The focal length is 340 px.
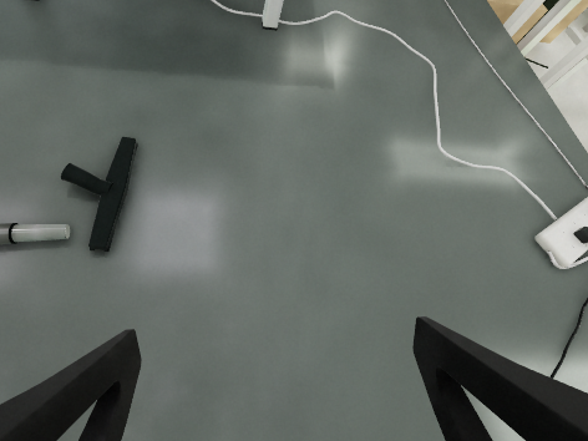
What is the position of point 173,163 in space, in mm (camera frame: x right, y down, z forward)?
(-295, -140, 793)

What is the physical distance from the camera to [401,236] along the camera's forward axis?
0.876m

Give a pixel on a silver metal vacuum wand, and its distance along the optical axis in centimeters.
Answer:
(4, 233), 59.8 centimeters

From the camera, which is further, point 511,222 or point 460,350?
point 511,222

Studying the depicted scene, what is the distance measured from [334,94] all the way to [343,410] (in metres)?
0.833

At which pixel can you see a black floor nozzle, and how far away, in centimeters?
[126,155], 73.6 centimeters

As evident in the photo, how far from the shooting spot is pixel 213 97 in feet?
2.987

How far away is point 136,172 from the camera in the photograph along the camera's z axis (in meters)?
0.758

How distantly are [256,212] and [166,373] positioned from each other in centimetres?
37.0

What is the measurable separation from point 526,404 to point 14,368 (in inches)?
29.13

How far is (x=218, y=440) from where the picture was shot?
23.65 inches

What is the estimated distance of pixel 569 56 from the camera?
4.183ft

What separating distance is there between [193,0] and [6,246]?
0.940 metres

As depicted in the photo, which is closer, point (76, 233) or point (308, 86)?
point (76, 233)

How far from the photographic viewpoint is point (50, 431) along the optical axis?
0.068 meters

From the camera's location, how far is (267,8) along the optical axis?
102.6 centimetres

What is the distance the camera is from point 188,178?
0.787m

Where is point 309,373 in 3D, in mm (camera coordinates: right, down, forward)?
(26, 289, 684)

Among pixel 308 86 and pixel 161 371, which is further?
pixel 308 86
